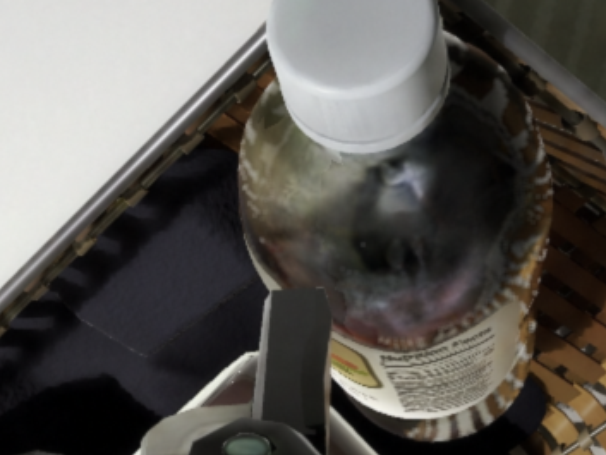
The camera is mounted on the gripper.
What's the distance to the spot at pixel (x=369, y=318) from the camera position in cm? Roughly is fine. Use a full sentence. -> The distance from the camera to the spot at pixel (x=369, y=318) is 27 centimeters.
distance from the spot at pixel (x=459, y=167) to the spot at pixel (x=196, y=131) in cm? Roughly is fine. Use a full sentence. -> Taking depth into account, the spot at pixel (x=459, y=167) and the spot at pixel (x=196, y=131) are 6 centimeters apart.
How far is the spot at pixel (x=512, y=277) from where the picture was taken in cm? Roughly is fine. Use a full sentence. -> The camera sees the spot at pixel (x=512, y=277) at a depth of 27 centimeters.
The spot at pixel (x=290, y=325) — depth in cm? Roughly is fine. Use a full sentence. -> The spot at pixel (x=290, y=325) appears at a camera distance of 15 centimeters.
